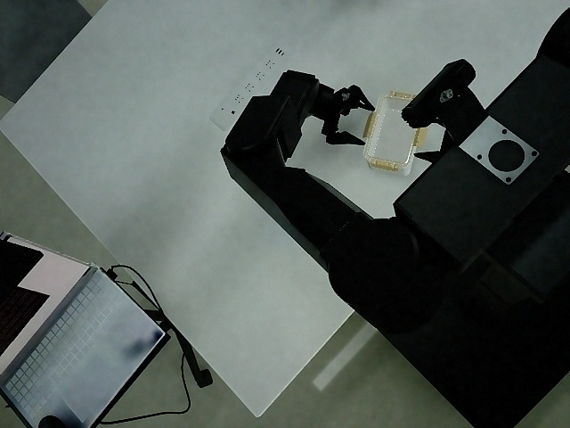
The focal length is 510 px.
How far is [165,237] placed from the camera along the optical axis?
135.8 centimetres

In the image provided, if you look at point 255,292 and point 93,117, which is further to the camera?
point 93,117

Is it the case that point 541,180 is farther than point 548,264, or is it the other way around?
point 548,264

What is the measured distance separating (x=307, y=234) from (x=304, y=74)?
47.3 cm

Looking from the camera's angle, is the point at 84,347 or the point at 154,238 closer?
the point at 84,347

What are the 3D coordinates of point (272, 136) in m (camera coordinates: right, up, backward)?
(-0.021, 0.134, -0.893)

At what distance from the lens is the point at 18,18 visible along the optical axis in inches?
66.53

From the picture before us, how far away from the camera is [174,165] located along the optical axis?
4.603 feet

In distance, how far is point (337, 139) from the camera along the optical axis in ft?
3.836

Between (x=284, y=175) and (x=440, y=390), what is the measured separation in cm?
105.5

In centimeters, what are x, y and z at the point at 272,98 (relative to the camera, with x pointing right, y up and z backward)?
(-2.4, 21.5, -96.2)

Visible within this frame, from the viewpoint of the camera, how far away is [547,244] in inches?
26.98

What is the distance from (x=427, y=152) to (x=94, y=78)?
1014 millimetres

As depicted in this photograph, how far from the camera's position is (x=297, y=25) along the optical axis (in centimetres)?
140.6

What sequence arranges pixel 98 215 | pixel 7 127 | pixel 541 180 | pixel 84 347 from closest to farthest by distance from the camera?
pixel 541 180, pixel 84 347, pixel 98 215, pixel 7 127

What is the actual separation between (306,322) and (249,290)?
0.533 ft

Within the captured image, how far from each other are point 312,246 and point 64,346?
29.68 inches

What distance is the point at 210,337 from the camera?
4.135 feet

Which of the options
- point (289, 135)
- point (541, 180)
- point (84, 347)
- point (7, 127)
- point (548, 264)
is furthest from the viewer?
point (7, 127)

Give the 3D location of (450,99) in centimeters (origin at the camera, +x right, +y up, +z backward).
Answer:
(19.6, 13.6, -61.0)

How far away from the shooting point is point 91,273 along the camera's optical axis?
1.194m

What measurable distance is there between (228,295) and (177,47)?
0.738 m

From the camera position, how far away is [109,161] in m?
1.461
